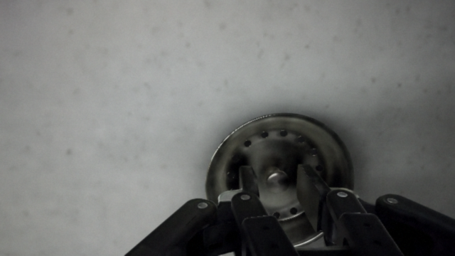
lateral offset of point (95, 58) from the gripper fingers, in inches?
left by 4.0

Which side would I find point (396, 99) on relative to my fingers, left or right?
right

From the wrist camera view, how far is point (130, 171) from the fingertips, in inches?
3.4

If the gripper moves 1 in in the direction it points, is it still short of point (95, 58), or not?
No.

What's the approach distance from the fingertips to point (396, 99), in inches?
0.5

